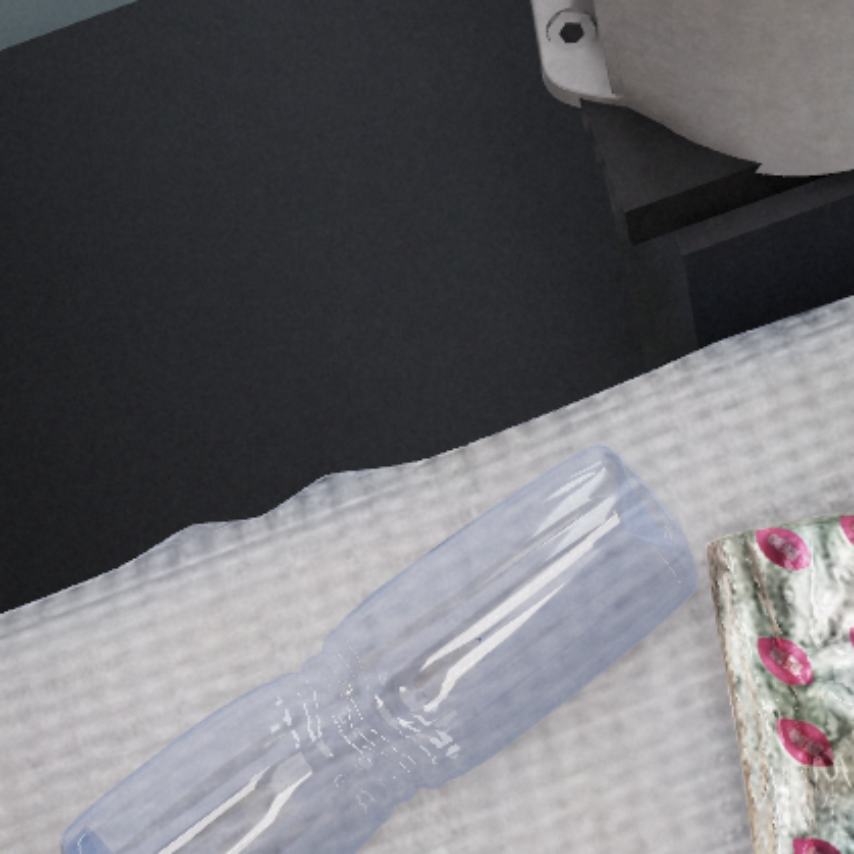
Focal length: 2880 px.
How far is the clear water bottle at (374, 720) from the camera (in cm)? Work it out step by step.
True size ≈ 5.4 cm
Opposite edges: (322, 649), (425, 788)
Size in pixels = √((425 − 322)² + (788 − 649)²) = 173 px
Depth = focal length × true size / size in pixels = 2880 × 5.4 / 173 = 89.9 cm
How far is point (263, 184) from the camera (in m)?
1.649
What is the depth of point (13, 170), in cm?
166.6
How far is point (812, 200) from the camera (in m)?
0.984
